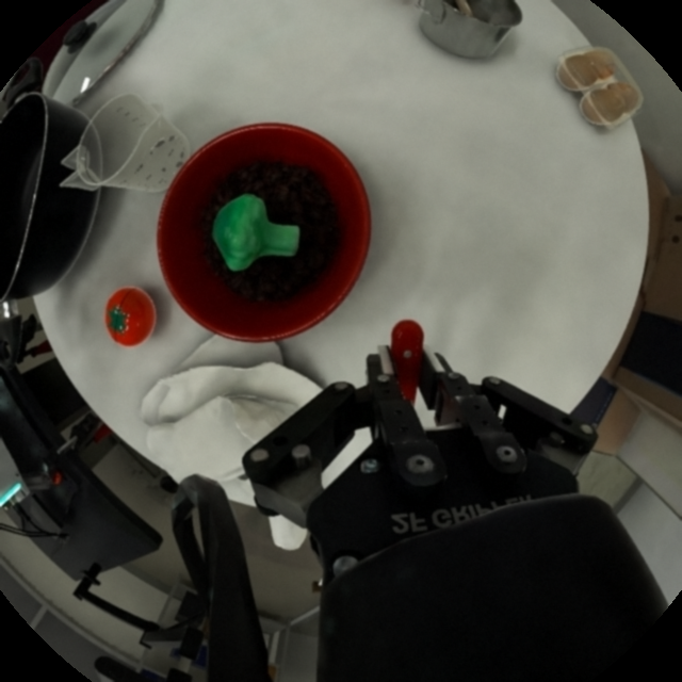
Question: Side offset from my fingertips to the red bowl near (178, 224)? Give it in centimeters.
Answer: 16.8 left

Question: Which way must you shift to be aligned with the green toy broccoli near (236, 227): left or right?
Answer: left

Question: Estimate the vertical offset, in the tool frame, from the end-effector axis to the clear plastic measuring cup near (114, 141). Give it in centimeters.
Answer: 18.3 up

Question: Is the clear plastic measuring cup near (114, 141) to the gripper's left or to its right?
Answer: left

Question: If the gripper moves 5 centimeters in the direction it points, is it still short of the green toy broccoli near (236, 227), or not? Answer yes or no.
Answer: No

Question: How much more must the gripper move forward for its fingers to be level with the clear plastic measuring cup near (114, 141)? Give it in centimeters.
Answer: 7.0

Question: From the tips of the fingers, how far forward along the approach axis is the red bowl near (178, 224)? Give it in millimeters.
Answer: 64

